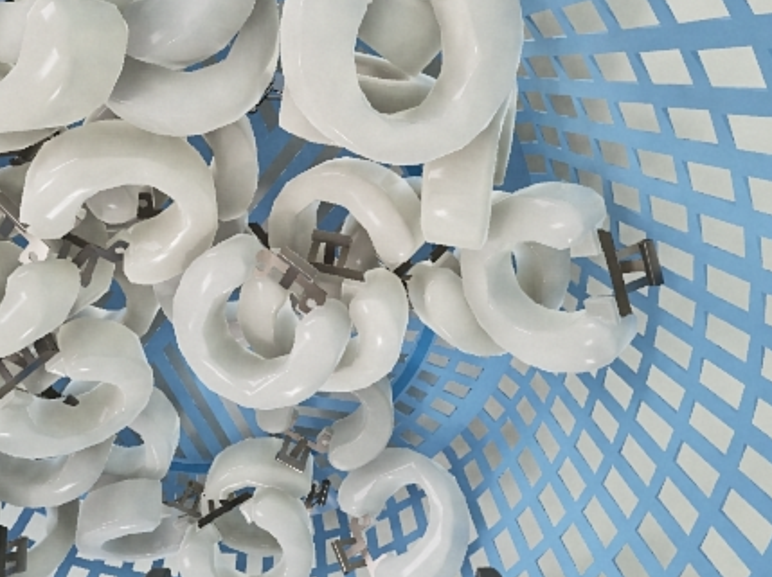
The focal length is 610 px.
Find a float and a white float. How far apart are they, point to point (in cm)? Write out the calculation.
Float: pixel (412, 570), depth ≈ 17.1 cm
White float: pixel (355, 444), depth ≈ 18.4 cm
Gap in the image plane ≈ 3.4 cm
Depth gap = 18.4 − 17.1 = 1.3 cm
Total distance = √(gap in the image plane² + depth gap²) = √(3.4² + 1.3²) = 3.6 cm
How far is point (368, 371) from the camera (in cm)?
14.9
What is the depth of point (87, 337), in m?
0.150
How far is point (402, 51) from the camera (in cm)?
11.5
